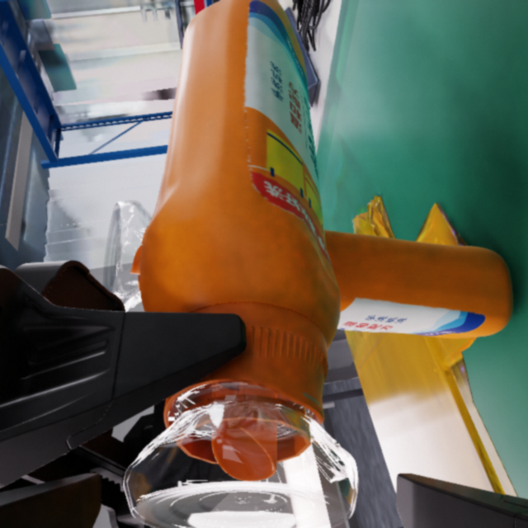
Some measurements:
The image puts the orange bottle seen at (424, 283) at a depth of 296 millimeters.
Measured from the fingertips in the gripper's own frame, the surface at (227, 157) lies 8 millimeters to the left, 101 millimeters up and 36 millimeters forward.
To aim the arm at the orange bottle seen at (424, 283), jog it 113 millimeters to the right and 45 millimeters up.
